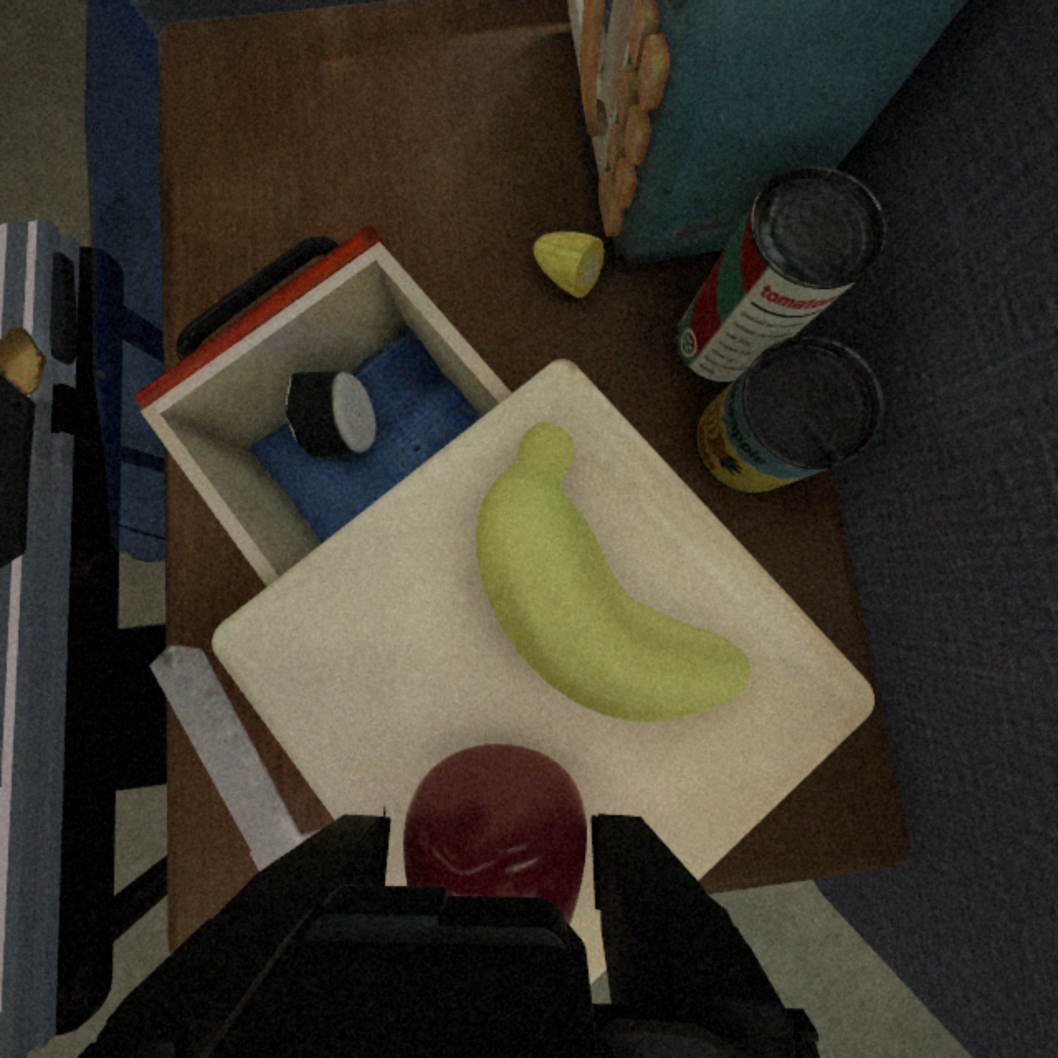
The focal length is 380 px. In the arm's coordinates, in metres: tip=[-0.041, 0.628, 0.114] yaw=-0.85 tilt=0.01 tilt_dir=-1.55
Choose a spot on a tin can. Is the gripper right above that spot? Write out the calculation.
Tin can: pixel (800, 435)
Going straight down, the gripper lands at: (498, 807)
Offset right in the image ≈ 0.138 m
Offset up in the image ≈ 0.134 m
Image right, in the arm's axes = (cos(yaw), sin(yaw)) = (cos(-0.85), sin(-0.85)) = (0.660, -0.751)
Image up, in the arm's axes = (-sin(yaw), cos(yaw)) = (0.751, 0.660)
Move = offset right × image right + offset up × image up = 0.138 × (0.660, -0.751) + 0.134 × (0.751, 0.660) = (0.192, -0.015) m
Target = tip + move = (-0.041, 0.628) + (0.192, -0.015) = (0.151, 0.613) m
Distance to move = √(0.192² + (-0.015)²) = 0.193 m
Lined up (within 0.02 m)? 0.193 ≥ 0.02, so no
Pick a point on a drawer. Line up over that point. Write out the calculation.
Drawer: pixel (349, 324)
Going straight down, the gripper lands at: (498, 807)
Offset right in the image ≈ -0.070 m
Offset up in the image ≈ 0.176 m
Image right, in the arm's axes = (cos(yaw), sin(yaw)) = (cos(-0.85), sin(-0.85)) = (0.660, -0.751)
Image up, in the arm's axes = (-sin(yaw), cos(yaw)) = (0.751, 0.660)
Move = offset right × image right + offset up × image up = -0.070 × (0.660, -0.751) + 0.176 × (0.751, 0.660) = (0.086, 0.169) m
Target = tip + move = (-0.041, 0.628) + (0.086, 0.169) = (0.045, 0.797) m
Distance to move = √(0.086² + 0.169²) = 0.190 m
Lined up before the move (within 0.02 m)? 0.190 ≥ 0.02, so no
